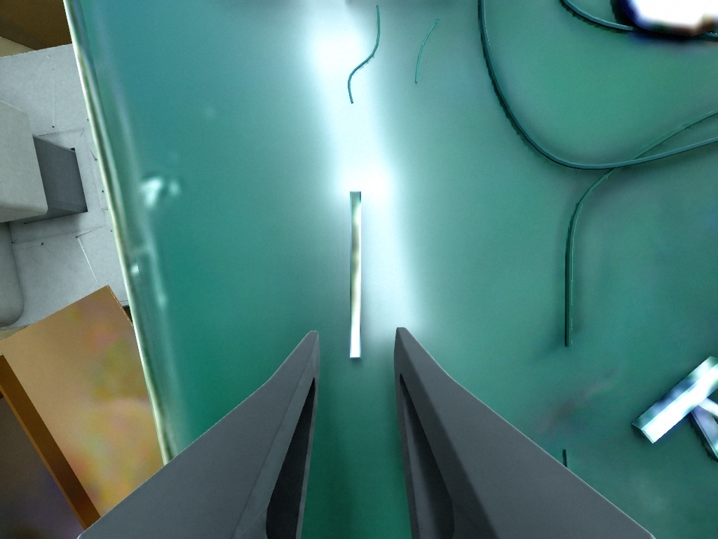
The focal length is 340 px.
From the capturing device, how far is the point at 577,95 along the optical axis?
0.161 meters

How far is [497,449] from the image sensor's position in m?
0.054

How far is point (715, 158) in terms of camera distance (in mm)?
163

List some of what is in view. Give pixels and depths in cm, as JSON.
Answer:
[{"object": "thin dark cable", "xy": [639, 29], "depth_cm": 15.9}, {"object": "thin stick", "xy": [354, 196], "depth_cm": 15.6}]

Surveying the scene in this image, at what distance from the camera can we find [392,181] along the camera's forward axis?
0.161 meters

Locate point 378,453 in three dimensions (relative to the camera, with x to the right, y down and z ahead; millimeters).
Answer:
(9, 89, 164)

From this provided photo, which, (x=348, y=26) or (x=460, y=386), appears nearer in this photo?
(x=460, y=386)

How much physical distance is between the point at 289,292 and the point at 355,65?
0.112m

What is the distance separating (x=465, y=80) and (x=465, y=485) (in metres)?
0.168

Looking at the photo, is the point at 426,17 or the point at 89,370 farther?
the point at 89,370

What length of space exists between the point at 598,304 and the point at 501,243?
0.182ft

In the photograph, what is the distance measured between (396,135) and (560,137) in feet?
0.258

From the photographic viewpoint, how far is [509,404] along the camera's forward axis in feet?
0.540

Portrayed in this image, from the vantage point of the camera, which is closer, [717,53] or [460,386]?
[460,386]

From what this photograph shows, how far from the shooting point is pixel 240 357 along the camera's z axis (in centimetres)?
16.2

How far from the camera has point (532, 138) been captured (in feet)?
0.517

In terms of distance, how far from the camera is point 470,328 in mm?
163

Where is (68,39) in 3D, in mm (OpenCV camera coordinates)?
(-678, -535, 790)
